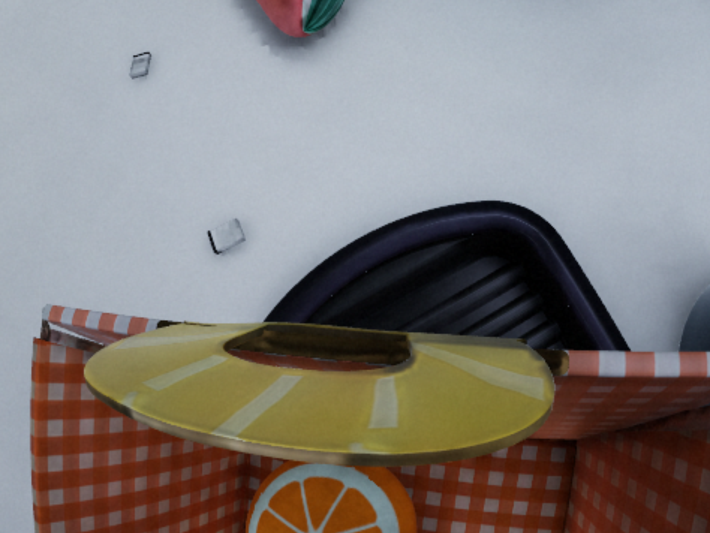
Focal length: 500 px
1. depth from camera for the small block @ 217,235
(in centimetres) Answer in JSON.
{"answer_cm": 25.1}
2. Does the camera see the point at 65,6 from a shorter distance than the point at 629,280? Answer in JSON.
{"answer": false}
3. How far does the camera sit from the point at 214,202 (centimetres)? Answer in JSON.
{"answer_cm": 26.3}
